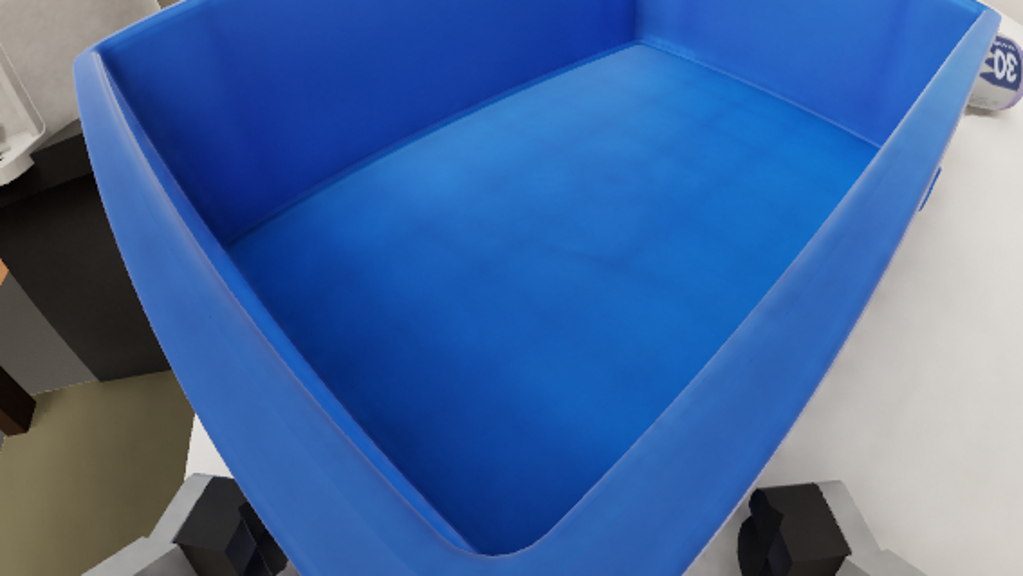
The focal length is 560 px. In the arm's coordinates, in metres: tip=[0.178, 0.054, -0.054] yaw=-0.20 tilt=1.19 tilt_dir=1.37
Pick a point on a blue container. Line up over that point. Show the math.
Blue container: at (495, 163)
Spot straight below the gripper: (512, 540)
Gap right in the image ≈ -0.009 m
Gap up in the image ≈ 0.116 m
Image right, in the arm's axes = (cos(yaw), sin(yaw)) = (cos(-0.20), sin(-0.20)) = (0.980, -0.199)
Image up, in the arm's axes = (-sin(yaw), cos(yaw)) = (0.199, 0.980)
Move = gap right * image right + gap up * image up = -0.009 * (0.980, -0.199) + 0.116 * (0.199, 0.980) = (0.014, 0.115) m
Goal = tip + move = (0.178, 0.054) + (0.014, 0.115) = (0.192, 0.169) m
Length of the move = sqrt(0.014^2 + 0.115^2) = 0.116 m
Lined up to begin with (within 0.02 m)? 0.116 >= 0.02, so no
